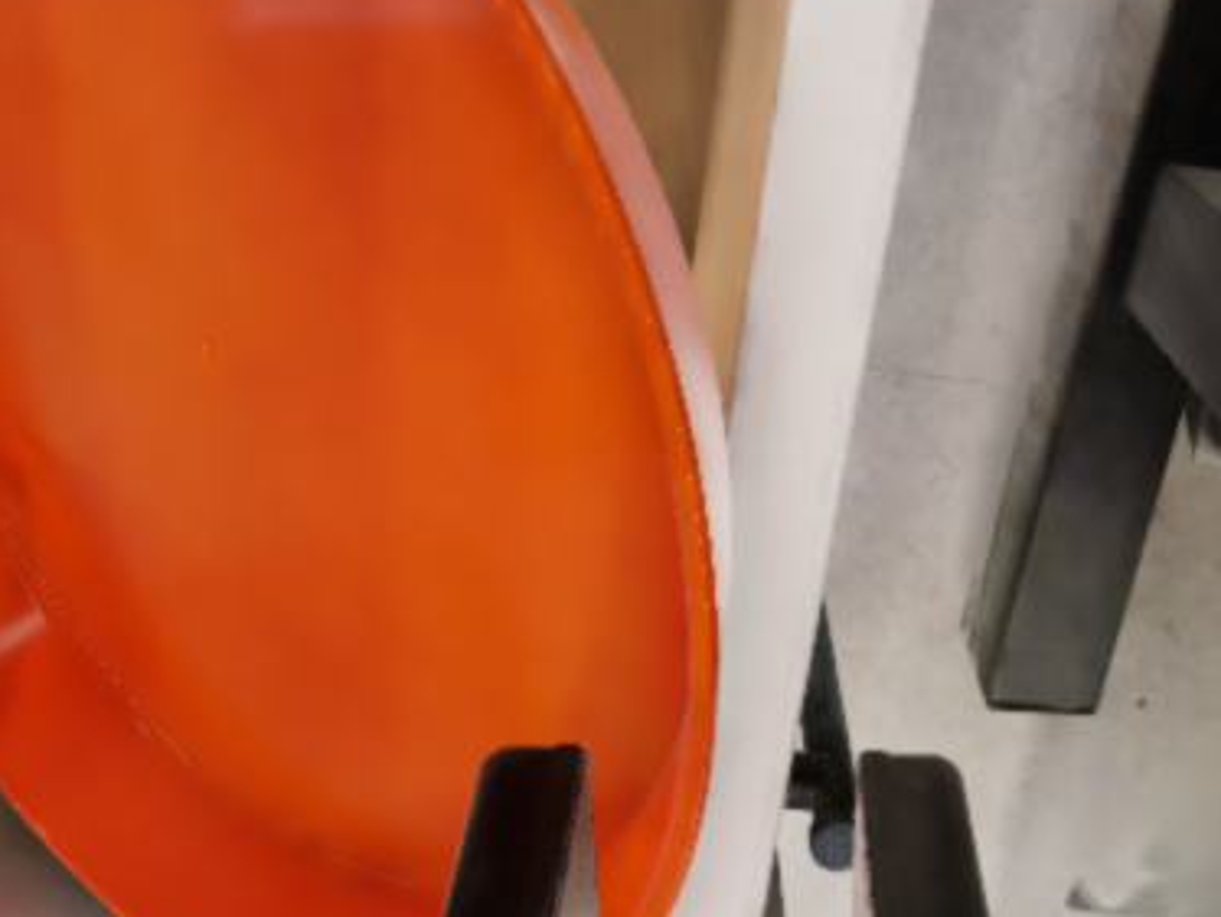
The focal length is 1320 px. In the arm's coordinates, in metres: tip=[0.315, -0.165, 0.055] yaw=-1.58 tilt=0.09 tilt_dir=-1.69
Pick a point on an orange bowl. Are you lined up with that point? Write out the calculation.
Orange bowl: pixel (318, 197)
Where the gripper would land: (715, 707)
Error right in the picture ≈ -0.042 m
Error up in the picture ≈ 0.030 m
Picture right, in the arm's axes = (cos(yaw), sin(yaw)) = (cos(-1.58), sin(-1.58)) = (-0.009, -1.000)
Picture up, in the arm's axes = (-sin(yaw), cos(yaw)) = (1.000, -0.009)
Move = error right · picture right + error up · picture up = -0.042 · (-0.009, -1.000) + 0.030 · (1.000, -0.009) = (0.030, 0.042) m
Target = tip + move = (0.315, -0.165) + (0.030, 0.042) = (0.345, -0.123) m
Length of the move = √(0.030² + 0.042²) = 0.052 m
Lined up (within 0.02 m)? 0.052 ≥ 0.02, so no
